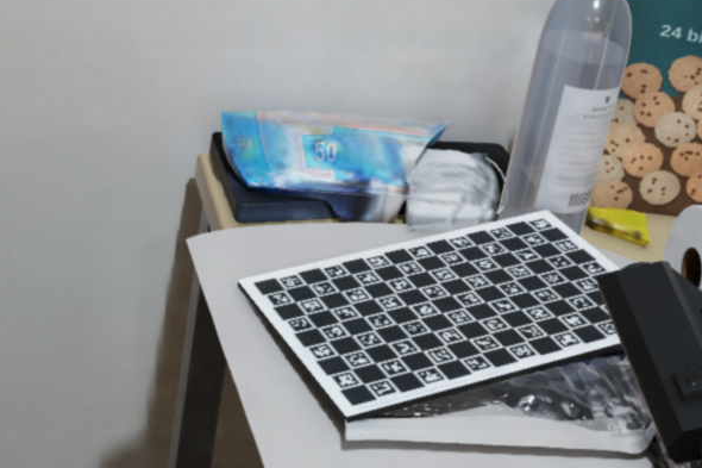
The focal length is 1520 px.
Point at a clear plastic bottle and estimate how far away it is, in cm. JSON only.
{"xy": [555, 179], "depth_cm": 134.3}
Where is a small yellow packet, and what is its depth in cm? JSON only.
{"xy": [619, 220], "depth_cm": 142.5}
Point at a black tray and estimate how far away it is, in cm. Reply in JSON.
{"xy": [249, 204], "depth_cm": 134.2}
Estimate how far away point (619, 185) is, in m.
1.469
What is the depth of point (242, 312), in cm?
121.5
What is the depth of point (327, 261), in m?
1.271
